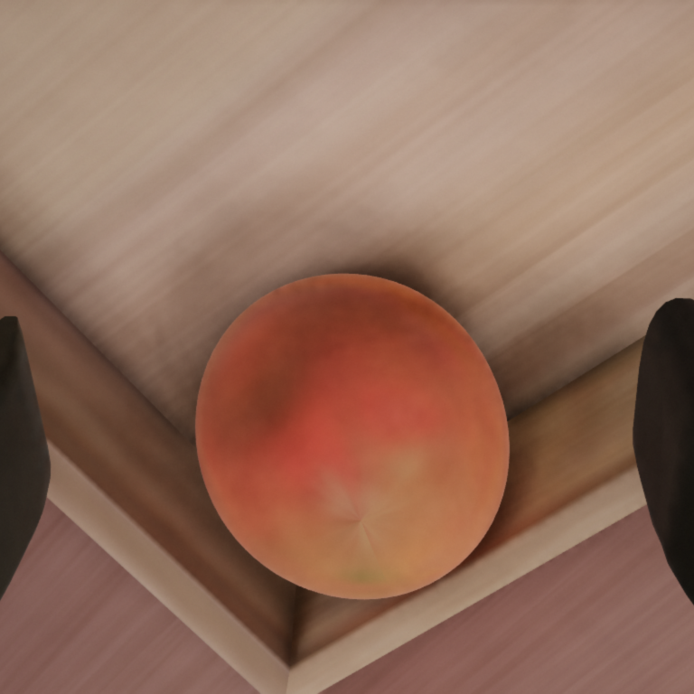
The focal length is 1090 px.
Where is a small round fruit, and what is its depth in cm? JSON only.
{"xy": [333, 417], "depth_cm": 16.3}
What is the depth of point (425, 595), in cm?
18.6
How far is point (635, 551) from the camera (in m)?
0.228
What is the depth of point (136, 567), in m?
0.183
